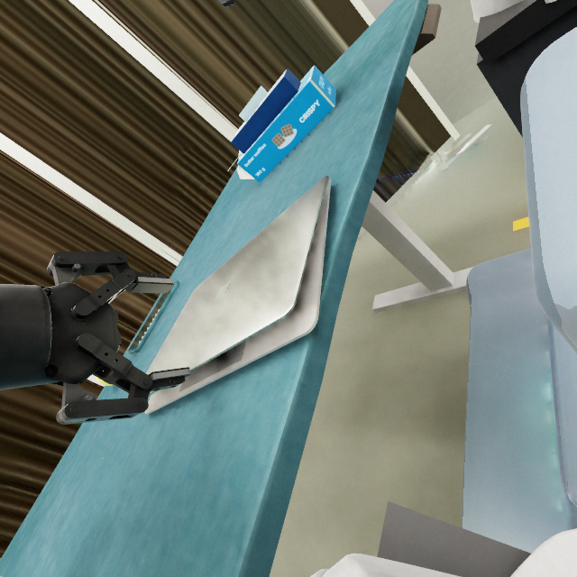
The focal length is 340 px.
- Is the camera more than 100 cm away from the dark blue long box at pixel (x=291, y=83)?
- No.
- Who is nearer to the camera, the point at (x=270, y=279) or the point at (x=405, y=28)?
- The point at (x=270, y=279).
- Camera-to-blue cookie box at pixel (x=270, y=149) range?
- 65.6 cm.
